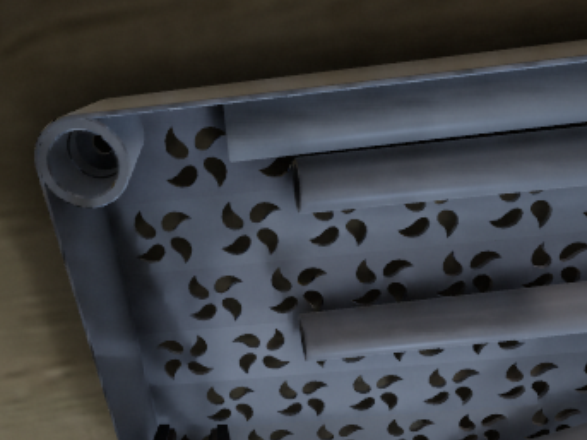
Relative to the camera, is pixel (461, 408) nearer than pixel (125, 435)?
no
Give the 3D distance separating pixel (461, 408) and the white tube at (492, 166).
~4.3 in
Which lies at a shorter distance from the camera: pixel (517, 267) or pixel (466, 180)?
pixel (466, 180)
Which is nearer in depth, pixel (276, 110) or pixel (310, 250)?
pixel (276, 110)
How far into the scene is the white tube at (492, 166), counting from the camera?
~5.3 in
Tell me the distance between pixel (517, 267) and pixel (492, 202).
~1.1 in
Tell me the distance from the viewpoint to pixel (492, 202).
~6.2 in
